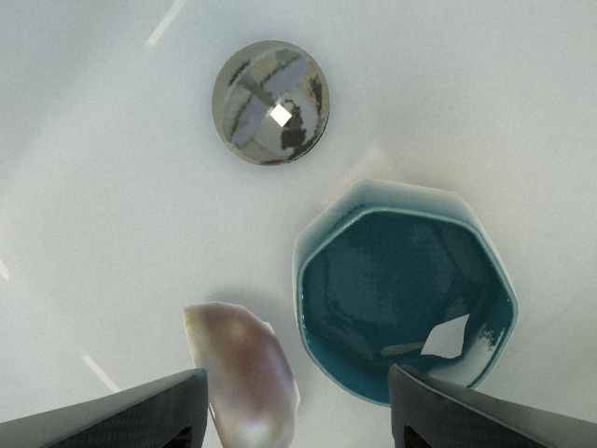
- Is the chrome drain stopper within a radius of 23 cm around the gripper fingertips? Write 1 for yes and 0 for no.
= 1
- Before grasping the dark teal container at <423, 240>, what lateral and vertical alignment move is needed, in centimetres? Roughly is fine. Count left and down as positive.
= -7, -2
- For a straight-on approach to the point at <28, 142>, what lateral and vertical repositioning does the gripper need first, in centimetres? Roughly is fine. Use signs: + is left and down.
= +16, -7
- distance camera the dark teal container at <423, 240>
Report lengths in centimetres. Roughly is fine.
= 19
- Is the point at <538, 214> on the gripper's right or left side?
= right
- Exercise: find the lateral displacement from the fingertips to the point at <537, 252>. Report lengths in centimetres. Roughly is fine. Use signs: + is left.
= -12
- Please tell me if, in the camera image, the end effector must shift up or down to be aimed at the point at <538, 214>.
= up
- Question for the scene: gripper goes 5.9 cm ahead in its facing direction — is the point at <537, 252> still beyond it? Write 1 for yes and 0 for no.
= 1
